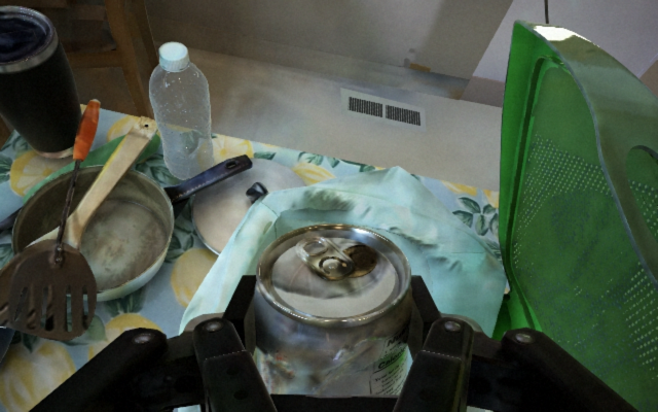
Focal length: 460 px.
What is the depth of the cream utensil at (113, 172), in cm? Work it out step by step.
Real span ≈ 18.0 cm
Opposite edges: (67, 243), (149, 118)
Span in the image = √((149 − 67)² + (243 − 118)²) = 149 px
Depth = focal length × real span / span in the image = 460 × 18.0 / 149 = 55.6 cm
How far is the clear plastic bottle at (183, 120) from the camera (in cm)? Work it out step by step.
Real span ≈ 6.0 cm
Opposite edges: (156, 123), (210, 118)
Span in the image = √((210 − 156)² + (123 − 118)²) = 54 px
Depth = focal length × real span / span in the image = 460 × 6.0 / 54 = 51.1 cm
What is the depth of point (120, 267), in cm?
52.5
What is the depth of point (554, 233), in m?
0.269
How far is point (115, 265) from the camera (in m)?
0.525
